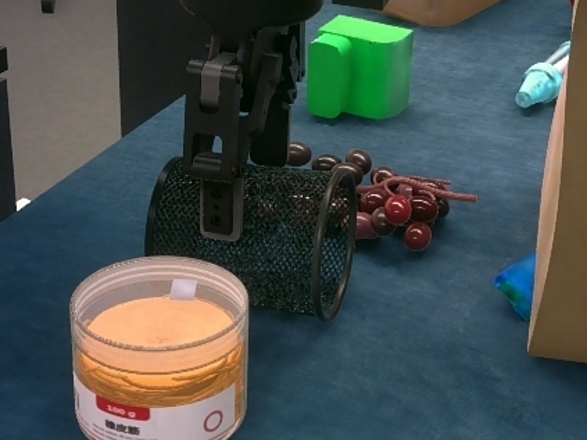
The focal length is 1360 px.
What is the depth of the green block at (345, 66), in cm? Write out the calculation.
True size ≈ 8.0 cm
Endpoints: (308, 64), (410, 71)
Size in the image = sqrt((410 - 308)^2 + (71 - 64)^2) = 102 px
Depth = focal length * true size / size in the image = 1360 * 8.0 / 102 = 106.7 cm
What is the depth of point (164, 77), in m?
1.439
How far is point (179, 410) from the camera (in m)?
0.639
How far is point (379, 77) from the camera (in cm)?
100.7
